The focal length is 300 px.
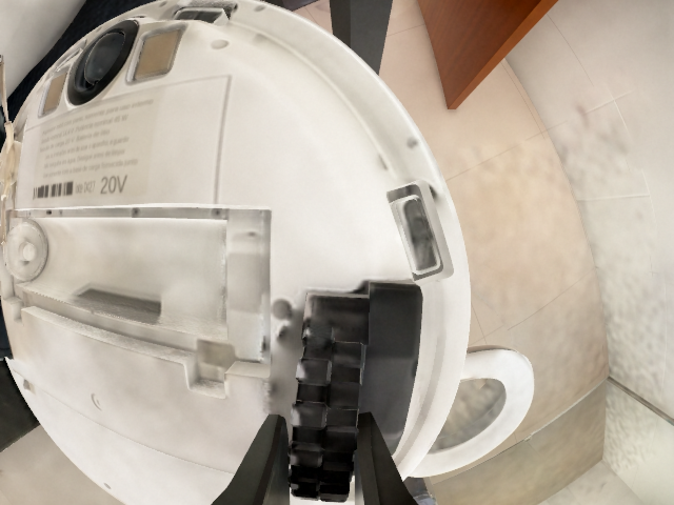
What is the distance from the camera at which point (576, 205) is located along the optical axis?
933 mm

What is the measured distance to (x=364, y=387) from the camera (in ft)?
0.286

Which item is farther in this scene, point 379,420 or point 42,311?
point 42,311

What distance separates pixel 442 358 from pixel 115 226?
0.180 meters

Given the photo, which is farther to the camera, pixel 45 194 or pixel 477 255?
pixel 477 255

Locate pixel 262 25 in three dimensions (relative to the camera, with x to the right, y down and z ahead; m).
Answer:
(-0.031, -0.096, 0.096)

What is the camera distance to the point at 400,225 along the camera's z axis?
10.2 cm

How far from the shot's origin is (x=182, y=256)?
14.4 centimetres

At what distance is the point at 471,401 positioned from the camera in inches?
29.70

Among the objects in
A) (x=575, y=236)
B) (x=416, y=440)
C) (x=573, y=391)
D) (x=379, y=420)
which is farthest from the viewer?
(x=573, y=391)

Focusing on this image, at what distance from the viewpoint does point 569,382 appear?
100.7 centimetres

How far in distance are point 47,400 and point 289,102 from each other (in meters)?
0.265

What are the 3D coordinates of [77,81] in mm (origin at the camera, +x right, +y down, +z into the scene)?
(-134, -88, 91)

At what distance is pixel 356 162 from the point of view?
0.313 feet

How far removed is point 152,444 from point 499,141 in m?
1.196

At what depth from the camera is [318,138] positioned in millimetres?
91

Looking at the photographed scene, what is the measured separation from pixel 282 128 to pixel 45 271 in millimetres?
215
